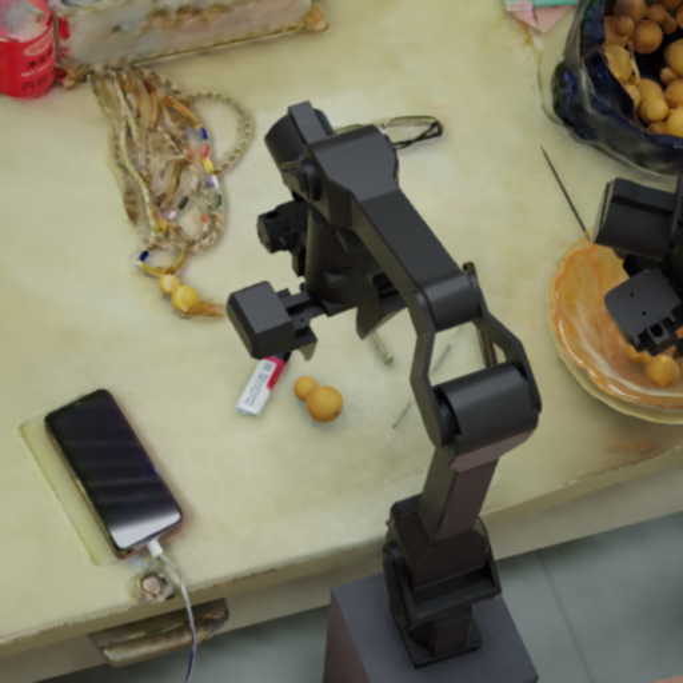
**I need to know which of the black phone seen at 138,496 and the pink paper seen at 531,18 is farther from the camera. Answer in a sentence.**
Checking the black phone seen at 138,496 against the pink paper seen at 531,18, the farther from the camera turns out to be the pink paper.

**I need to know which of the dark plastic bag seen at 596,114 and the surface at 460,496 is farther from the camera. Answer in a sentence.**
Checking the dark plastic bag seen at 596,114 against the surface at 460,496, the farther from the camera turns out to be the dark plastic bag seen at 596,114.

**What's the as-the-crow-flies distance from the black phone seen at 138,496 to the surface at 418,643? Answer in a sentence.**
As the crow flies, the black phone seen at 138,496 to the surface at 418,643 is 0.29 metres.

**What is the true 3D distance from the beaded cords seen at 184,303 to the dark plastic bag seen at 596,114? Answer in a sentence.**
The estimated distance from the dark plastic bag seen at 596,114 to the beaded cords seen at 184,303 is 0.44 metres.

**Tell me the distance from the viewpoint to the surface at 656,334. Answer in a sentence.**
The surface at 656,334 appears at a camera distance of 2.23 metres.

